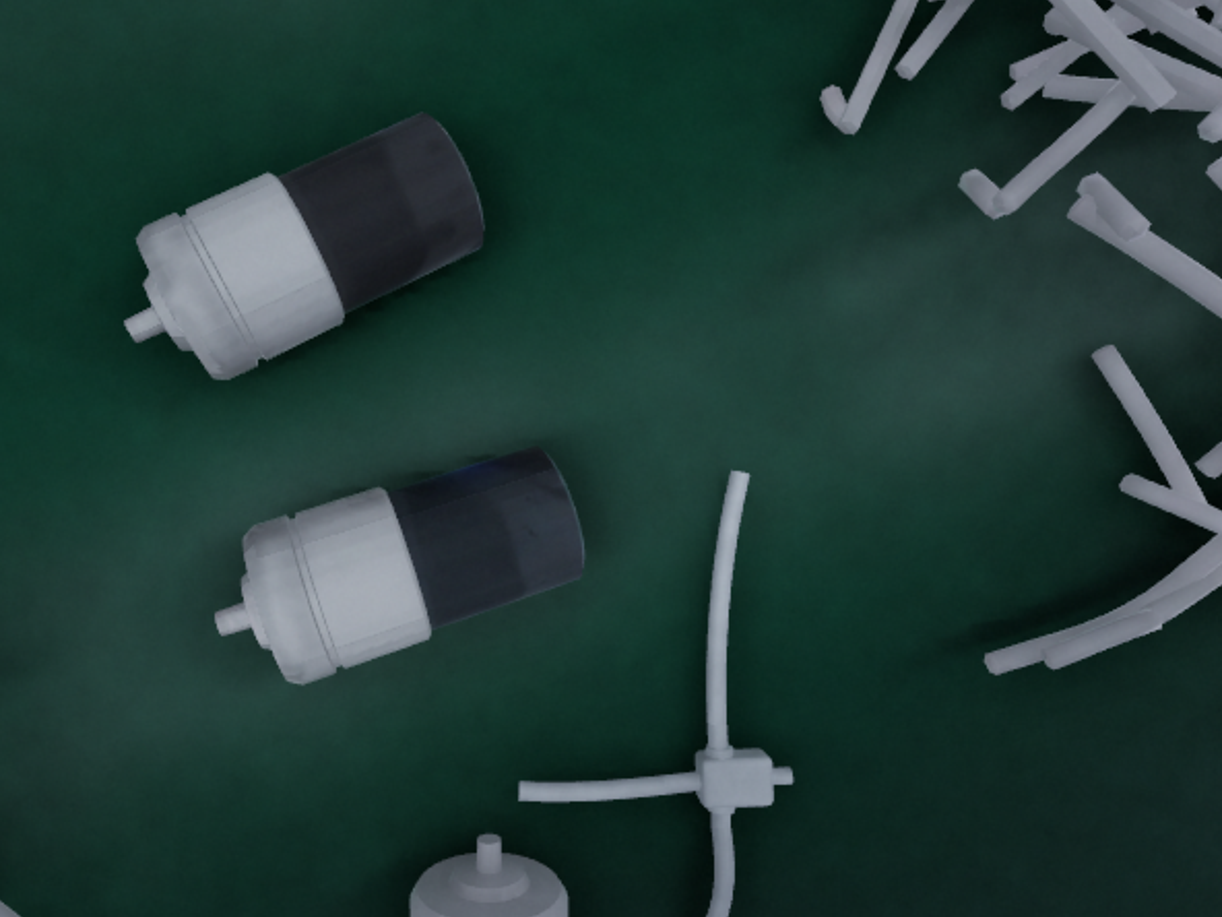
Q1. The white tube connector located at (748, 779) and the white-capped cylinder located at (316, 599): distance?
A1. around 0.085 metres

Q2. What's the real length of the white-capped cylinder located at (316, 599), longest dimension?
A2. around 0.060 metres

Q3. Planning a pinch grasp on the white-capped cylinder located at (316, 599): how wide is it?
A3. around 0.026 metres

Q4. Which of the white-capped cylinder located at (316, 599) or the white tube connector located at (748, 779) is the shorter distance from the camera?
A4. the white-capped cylinder

